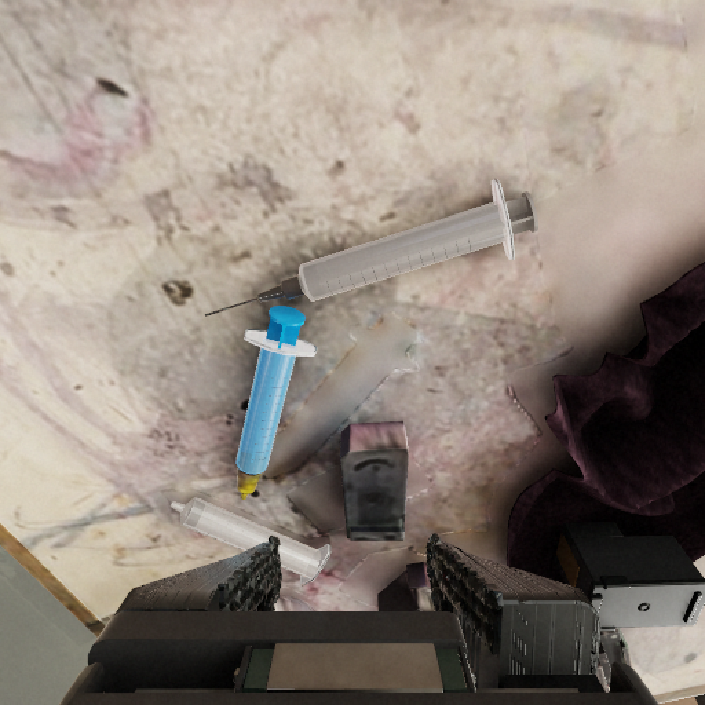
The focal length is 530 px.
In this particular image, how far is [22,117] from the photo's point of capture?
18.6cm

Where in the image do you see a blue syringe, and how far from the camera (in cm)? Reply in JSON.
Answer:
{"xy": [252, 450], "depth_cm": 23.9}

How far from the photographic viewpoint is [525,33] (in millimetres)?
173

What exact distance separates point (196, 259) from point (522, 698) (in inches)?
7.08

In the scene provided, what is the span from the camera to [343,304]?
22.0 centimetres

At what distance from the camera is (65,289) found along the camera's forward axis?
218mm

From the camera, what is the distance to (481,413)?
0.25 m

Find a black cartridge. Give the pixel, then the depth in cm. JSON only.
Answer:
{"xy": [371, 518], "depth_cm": 25.2}

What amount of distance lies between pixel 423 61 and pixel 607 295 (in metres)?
0.12

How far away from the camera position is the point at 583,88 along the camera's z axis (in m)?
0.18

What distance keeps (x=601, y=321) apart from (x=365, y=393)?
4.13 inches

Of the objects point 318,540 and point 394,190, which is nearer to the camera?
point 394,190

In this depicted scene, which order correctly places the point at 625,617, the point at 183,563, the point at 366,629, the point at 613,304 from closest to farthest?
the point at 366,629 → the point at 613,304 → the point at 625,617 → the point at 183,563

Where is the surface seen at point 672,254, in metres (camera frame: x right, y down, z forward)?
(0.126, -0.039, 0.209)

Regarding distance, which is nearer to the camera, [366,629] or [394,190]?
[366,629]

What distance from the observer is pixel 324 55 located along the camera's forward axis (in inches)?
6.95

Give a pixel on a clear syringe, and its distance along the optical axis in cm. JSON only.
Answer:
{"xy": [489, 227], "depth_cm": 18.9}

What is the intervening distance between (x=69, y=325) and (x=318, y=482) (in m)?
0.14

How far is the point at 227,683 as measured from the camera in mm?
100

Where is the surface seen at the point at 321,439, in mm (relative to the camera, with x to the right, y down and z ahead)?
(-15, 42, 254)
